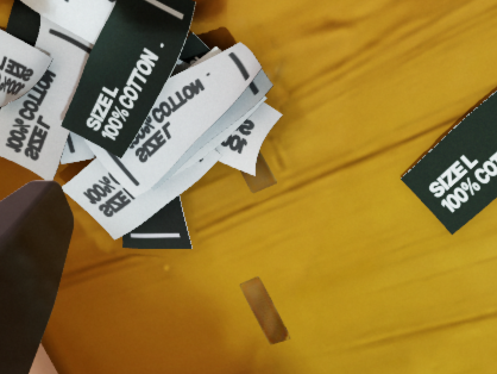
**Question:** Is the gripper pointing at the point at (125,55) tightly enough, meaning within 2 inches?
**Answer:** No

**Question:** Would a 18 inches advance of the TCP along its approach vector fall short of the tag seen at (0,72)?
**Answer:** No

**Question:** After going 10 inches forward, am I still short of the black tag seen at (450,170)?
**Answer:** No

**Question:** How far is the point at (58,18) from my fingertips? Answer in a sentence.
**Answer:** Distance is 9.4 inches.

